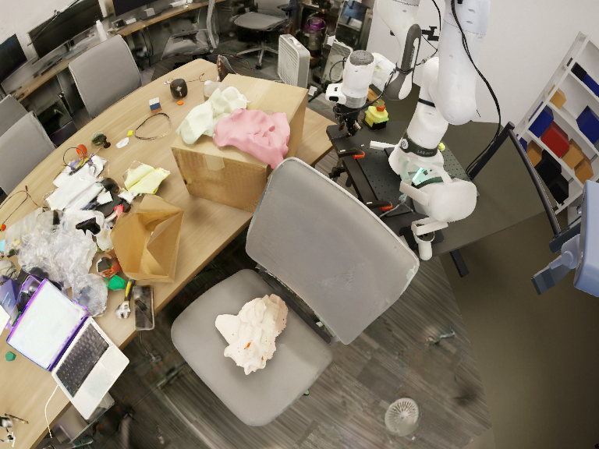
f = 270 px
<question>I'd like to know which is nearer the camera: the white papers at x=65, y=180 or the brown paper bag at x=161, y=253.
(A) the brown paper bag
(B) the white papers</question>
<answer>A</answer>
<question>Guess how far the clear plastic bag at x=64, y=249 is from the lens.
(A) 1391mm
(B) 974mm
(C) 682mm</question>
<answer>C</answer>
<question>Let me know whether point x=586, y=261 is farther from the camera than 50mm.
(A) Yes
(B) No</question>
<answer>A</answer>
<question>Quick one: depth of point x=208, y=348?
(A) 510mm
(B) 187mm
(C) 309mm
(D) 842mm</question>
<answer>D</answer>
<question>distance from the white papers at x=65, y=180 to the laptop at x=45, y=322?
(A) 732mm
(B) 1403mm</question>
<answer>A</answer>
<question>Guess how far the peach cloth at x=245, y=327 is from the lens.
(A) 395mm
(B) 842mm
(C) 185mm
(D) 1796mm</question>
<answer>B</answer>
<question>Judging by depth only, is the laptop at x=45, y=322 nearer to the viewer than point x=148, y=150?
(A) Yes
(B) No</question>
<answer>A</answer>
